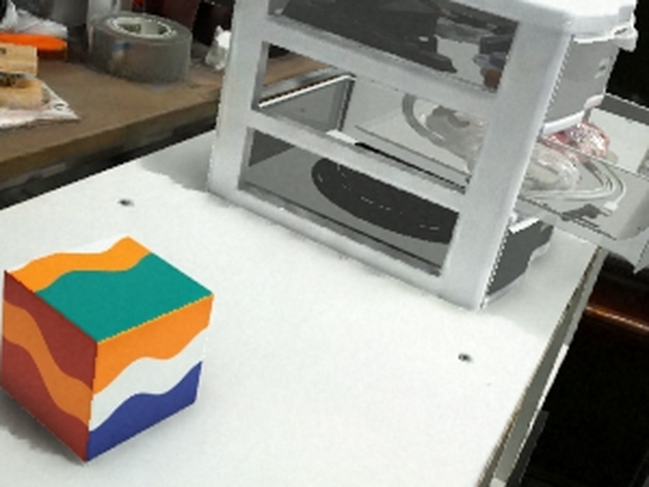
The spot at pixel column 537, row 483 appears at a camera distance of one thousand six hundred twenty-five millimetres.
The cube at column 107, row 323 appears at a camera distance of two hundred ninety-four millimetres.
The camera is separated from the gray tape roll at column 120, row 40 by eight hundred ninety-three millimetres.
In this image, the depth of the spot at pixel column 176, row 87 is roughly nine hundred twenty-four millimetres.
